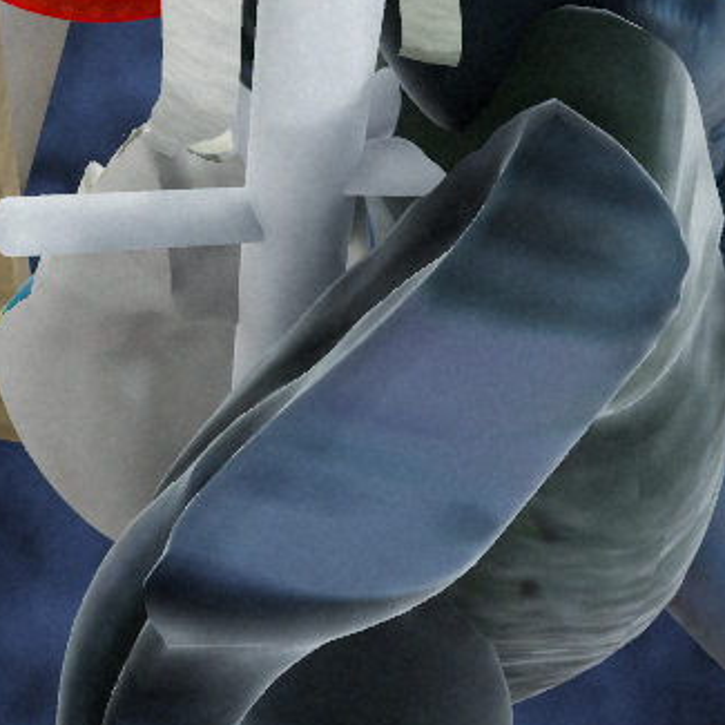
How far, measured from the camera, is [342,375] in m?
1.17

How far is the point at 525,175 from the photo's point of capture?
113.5 centimetres

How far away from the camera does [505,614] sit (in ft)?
5.30

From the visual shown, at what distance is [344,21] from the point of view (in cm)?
111.3

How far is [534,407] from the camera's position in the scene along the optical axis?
1.18 metres

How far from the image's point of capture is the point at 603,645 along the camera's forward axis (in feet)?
5.62

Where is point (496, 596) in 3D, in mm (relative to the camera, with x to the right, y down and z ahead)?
(55, 96, 1596)

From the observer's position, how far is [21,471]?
2.57 meters

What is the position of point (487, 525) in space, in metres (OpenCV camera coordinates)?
(0.039, 0.050, 1.205)

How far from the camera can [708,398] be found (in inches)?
57.63

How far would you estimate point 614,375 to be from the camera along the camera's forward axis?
3.874ft
